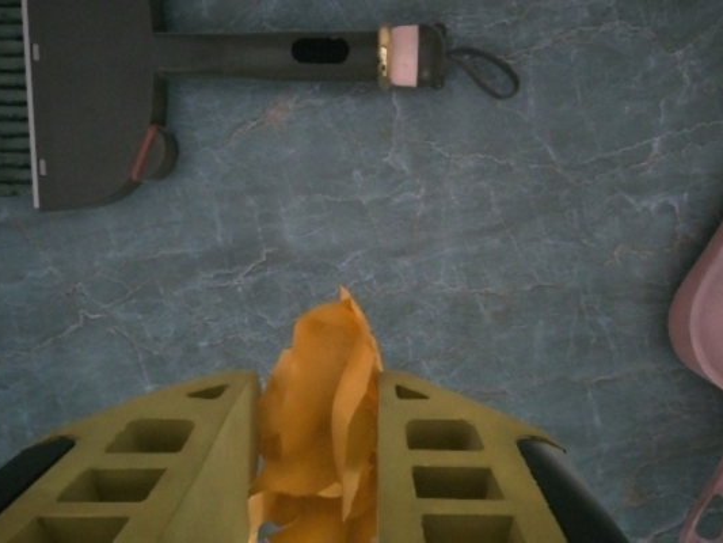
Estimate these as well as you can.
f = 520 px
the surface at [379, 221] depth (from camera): 11 inches
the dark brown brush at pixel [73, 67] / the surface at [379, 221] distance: 7 inches
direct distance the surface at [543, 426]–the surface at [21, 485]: 11 inches
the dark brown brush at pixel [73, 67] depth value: 10 inches
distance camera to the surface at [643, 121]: 10 inches
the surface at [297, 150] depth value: 11 inches
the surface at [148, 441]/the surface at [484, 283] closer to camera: The surface at [148, 441]
